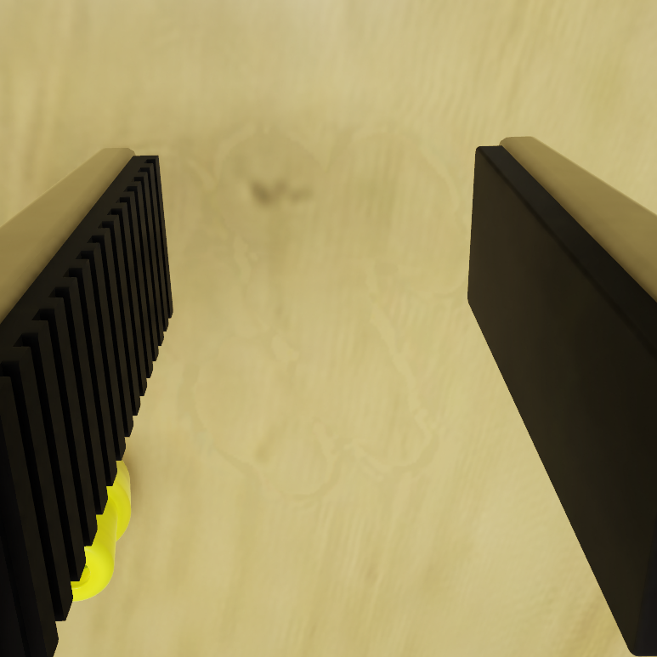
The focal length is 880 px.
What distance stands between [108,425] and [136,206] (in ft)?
0.09

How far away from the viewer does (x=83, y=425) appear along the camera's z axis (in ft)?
0.23

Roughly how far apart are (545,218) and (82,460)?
44mm

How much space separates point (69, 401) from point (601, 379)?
38 mm

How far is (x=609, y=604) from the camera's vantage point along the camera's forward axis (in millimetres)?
61

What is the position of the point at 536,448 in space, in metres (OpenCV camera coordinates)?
(0.019, 0.011, 0.080)

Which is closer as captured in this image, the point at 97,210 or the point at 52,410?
the point at 52,410

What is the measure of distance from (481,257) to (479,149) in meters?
0.01

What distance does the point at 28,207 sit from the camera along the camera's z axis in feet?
0.27

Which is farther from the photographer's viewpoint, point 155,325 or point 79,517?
point 155,325

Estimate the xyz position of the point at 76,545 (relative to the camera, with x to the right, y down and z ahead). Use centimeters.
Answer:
(-1.9, 1.6, 6.4)

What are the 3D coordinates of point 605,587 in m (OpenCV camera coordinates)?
(0.019, 0.018, 0.062)

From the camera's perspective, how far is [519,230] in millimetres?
85

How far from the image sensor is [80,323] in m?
0.07

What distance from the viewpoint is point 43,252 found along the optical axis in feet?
0.23

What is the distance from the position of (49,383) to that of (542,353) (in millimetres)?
42

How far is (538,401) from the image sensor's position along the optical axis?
0.260ft

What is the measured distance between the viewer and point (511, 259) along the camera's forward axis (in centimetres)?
8.9

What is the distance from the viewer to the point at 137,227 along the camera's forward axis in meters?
0.09

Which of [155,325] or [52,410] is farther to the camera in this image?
[155,325]

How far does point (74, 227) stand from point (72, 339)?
1.6cm
